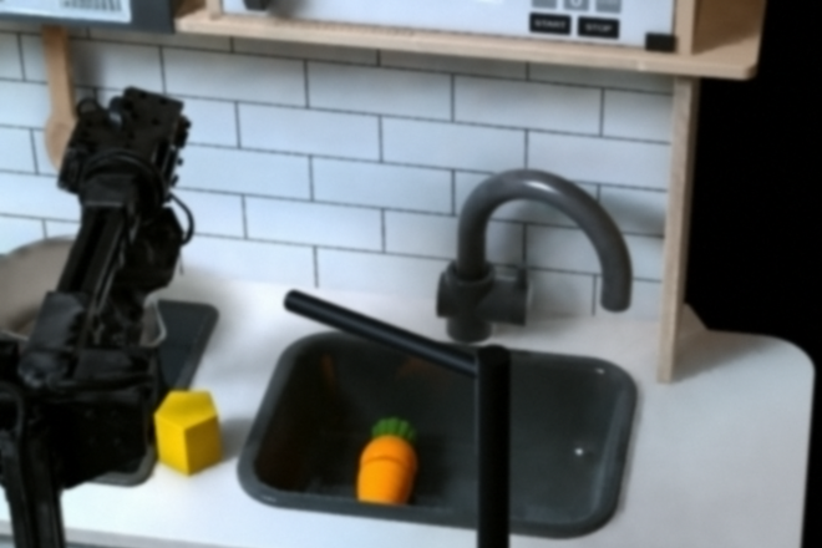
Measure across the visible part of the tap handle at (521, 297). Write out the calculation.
Real span: about 4.6 cm
Endpoints: (518, 326), (525, 262)
Span in the image = sqrt((525 - 518)^2 + (326 - 262)^2) = 64 px
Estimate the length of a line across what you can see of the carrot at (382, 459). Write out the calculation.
Real span: about 3.8 cm
Endpoints: (361, 457), (417, 463)
Span in the image = sqrt((417 - 361)^2 + (463 - 457)^2) = 56 px
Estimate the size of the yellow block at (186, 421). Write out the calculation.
Real span: about 5.4 cm
Endpoints: (183, 391), (192, 475)
Span in the image = sqrt((192 - 183)^2 + (475 - 391)^2) = 84 px
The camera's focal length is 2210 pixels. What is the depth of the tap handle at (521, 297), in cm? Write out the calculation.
Depth = focal length * real span / span in the image = 2210 * 4.6 / 64 = 158.8 cm
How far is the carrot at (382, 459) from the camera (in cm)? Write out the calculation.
Depth = focal length * real span / span in the image = 2210 * 3.8 / 56 = 150.0 cm
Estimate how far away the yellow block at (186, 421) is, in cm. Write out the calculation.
Depth = focal length * real span / span in the image = 2210 * 5.4 / 84 = 142.1 cm
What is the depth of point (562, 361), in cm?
149.7
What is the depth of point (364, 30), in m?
1.327
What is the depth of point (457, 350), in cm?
90.2
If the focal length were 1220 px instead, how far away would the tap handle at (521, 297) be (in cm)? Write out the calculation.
Depth = focal length * real span / span in the image = 1220 * 4.6 / 64 = 87.7 cm
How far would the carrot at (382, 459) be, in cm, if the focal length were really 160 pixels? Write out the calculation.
Depth = focal length * real span / span in the image = 160 * 3.8 / 56 = 10.9 cm
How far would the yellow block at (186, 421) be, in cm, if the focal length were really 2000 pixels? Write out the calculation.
Depth = focal length * real span / span in the image = 2000 * 5.4 / 84 = 128.6 cm
